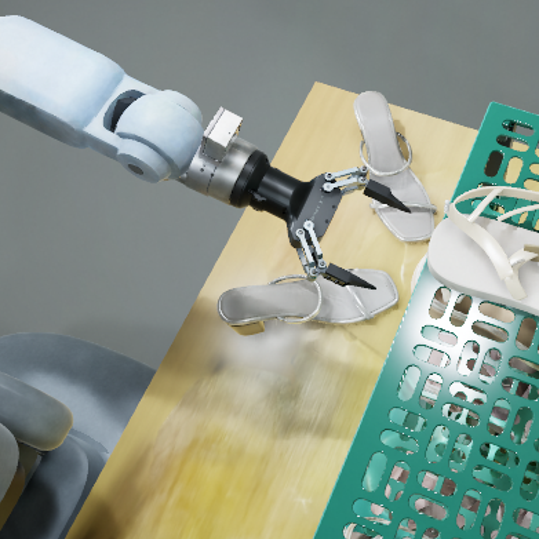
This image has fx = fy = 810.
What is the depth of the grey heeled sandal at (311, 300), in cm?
120.6
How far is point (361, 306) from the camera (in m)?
1.214
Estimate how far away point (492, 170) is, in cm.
95.4
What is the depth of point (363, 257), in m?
1.279
